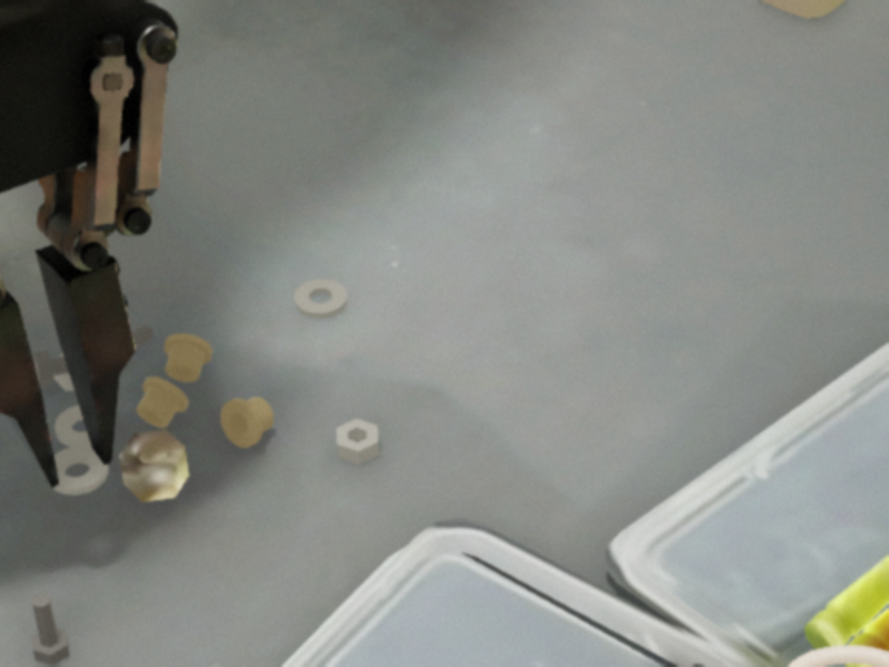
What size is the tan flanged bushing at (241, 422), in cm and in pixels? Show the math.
Real span ≈ 1.5 cm
Edge pixels: (221, 422), (273, 422)
Apparent span = 273 - 221 = 52 px
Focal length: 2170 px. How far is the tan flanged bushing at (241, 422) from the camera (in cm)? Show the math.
Distance from the camera = focal length * real span / apparent span = 2170 * 1.5 / 52 = 62.6 cm
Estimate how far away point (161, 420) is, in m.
0.61
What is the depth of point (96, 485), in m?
0.55
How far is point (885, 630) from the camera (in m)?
0.52
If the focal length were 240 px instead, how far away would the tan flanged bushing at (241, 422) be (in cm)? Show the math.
Distance from the camera = focal length * real span / apparent span = 240 * 1.5 / 52 = 6.9 cm
